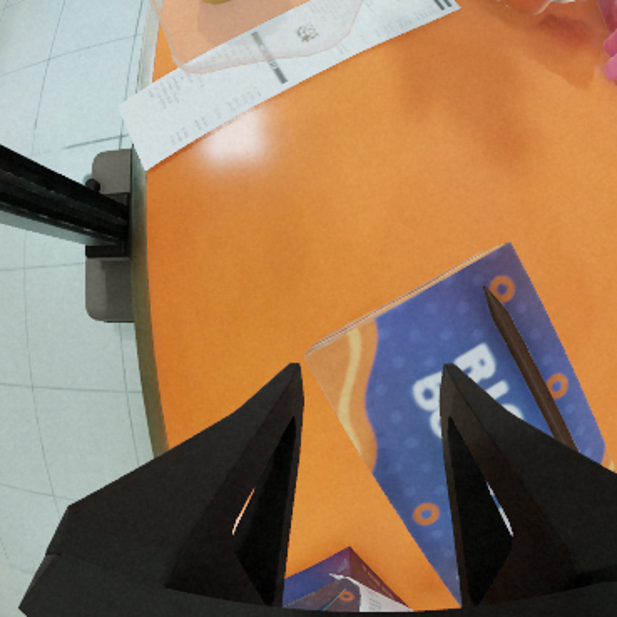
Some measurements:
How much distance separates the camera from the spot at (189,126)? I'd estimate 35.1 cm.
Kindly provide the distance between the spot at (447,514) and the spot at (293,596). Around 22.9 cm, point to point.
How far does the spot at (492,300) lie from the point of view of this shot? Roughly 17.5 cm from the viewpoint.
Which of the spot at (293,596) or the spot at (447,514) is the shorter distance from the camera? the spot at (447,514)
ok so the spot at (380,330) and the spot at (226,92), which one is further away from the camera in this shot Farther: the spot at (226,92)
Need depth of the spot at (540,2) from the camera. 28.6 cm.
